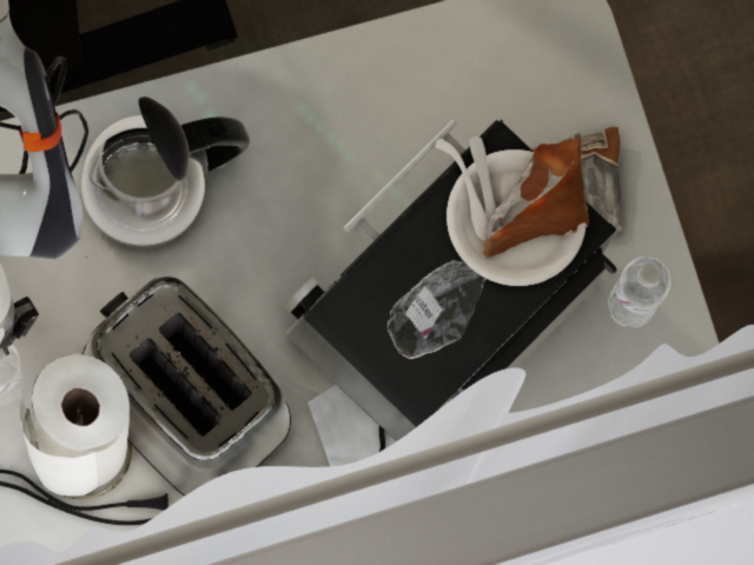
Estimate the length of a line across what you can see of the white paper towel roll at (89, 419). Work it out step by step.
Actual size: about 11.4 cm
Edges: (34, 419), (129, 419)
Size in pixels = 129 - 34 = 95 px
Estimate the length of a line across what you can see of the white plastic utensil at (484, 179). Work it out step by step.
Actual size: about 9.9 cm
Edges: (474, 136), (493, 213)
Size in pixels = sqrt((493 - 474)^2 + (213 - 136)^2) = 79 px
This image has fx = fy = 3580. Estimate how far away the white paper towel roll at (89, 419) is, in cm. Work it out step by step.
Depth = focal length * actual size / size in pixels = 3580 * 11.4 / 95 = 429.6 cm
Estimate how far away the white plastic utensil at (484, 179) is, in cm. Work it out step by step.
Depth = focal length * actual size / size in pixels = 3580 * 9.9 / 79 = 448.6 cm
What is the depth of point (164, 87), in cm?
468.0
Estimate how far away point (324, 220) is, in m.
4.651
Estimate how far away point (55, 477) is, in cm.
445.7
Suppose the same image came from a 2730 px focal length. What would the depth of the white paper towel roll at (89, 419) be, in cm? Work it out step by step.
Depth = focal length * actual size / size in pixels = 2730 * 11.4 / 95 = 327.6 cm
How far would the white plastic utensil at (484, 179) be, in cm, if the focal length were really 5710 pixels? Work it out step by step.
Depth = focal length * actual size / size in pixels = 5710 * 9.9 / 79 = 715.6 cm
